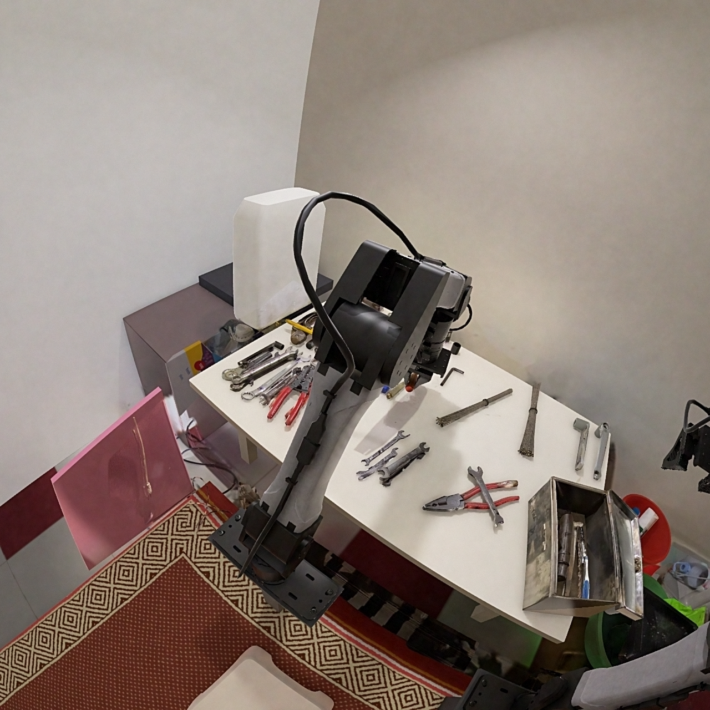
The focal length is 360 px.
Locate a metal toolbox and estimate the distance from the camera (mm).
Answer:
(541, 591), 428 mm

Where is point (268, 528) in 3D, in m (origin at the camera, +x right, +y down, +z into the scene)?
(-0.099, 0.199, 0.375)

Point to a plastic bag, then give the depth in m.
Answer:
(678, 582), 0.686 m

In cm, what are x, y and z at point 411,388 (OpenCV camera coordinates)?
(11.4, 6.6, 71.5)

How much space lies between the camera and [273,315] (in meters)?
0.850

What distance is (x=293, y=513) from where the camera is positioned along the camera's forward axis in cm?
37.2

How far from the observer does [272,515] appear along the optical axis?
0.373 metres

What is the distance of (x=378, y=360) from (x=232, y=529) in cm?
37.9

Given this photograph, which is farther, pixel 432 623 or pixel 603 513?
pixel 432 623

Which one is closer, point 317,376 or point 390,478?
point 317,376

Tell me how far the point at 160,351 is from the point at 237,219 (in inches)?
14.40

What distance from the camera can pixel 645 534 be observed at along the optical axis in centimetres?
78.8

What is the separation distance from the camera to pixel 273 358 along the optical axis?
81.0cm

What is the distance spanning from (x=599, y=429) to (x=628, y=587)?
1.377ft

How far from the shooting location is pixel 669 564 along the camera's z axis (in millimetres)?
781

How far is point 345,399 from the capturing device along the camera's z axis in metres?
0.342

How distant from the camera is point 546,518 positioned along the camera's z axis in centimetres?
52.2

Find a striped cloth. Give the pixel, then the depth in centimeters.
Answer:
[397, 622], 67.9 centimeters

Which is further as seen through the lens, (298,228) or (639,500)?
(639,500)

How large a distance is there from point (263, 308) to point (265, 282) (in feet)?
0.217
